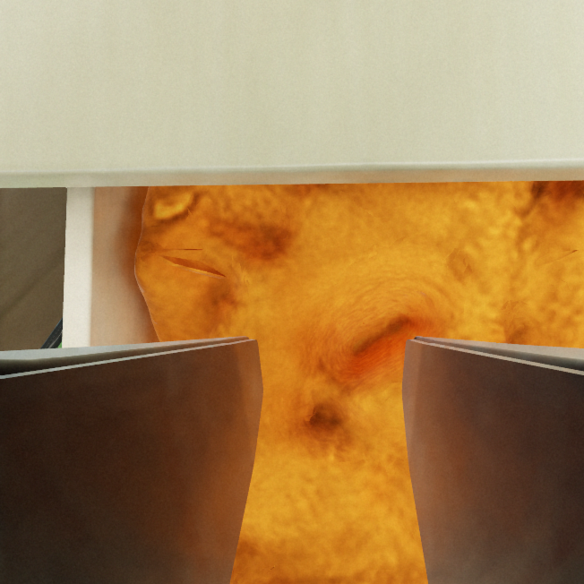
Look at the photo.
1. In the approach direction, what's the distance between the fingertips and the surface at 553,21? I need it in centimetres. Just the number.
3.7
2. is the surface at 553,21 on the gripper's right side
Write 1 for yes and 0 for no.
1
